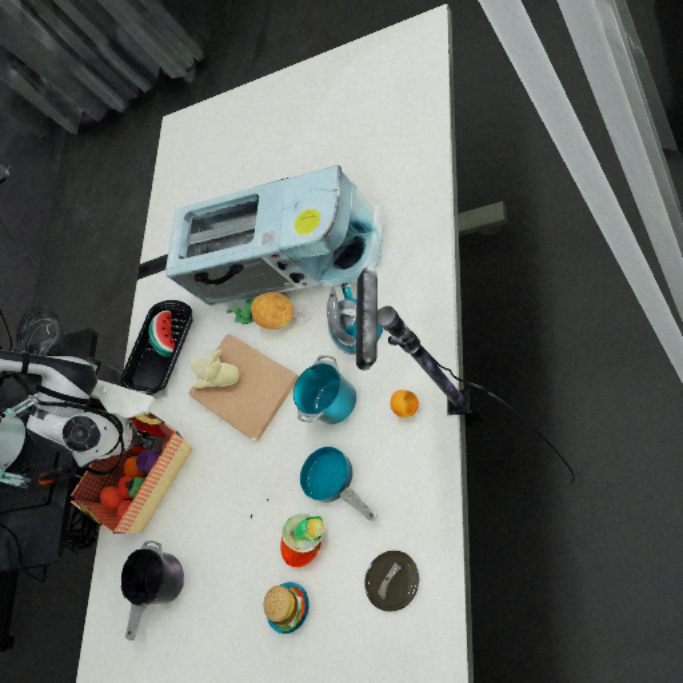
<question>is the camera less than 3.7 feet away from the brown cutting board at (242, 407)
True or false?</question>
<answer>false</answer>
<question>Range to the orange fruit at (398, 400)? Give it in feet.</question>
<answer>6 feet</answer>
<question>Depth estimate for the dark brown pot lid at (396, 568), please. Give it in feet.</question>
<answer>6 feet</answer>
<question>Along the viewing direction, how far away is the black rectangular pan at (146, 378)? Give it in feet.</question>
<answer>7 feet</answer>
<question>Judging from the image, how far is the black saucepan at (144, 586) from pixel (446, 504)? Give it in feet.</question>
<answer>2 feet</answer>
